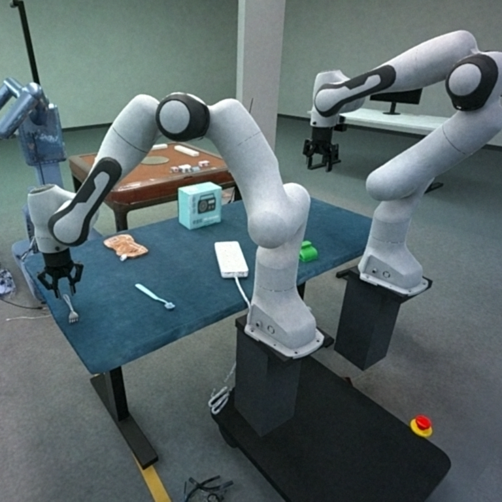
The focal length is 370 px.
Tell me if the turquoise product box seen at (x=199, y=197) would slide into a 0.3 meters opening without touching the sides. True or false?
True
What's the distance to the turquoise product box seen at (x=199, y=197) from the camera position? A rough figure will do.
About 1.6 meters
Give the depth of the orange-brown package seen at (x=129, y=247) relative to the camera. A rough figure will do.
About 1.5 meters
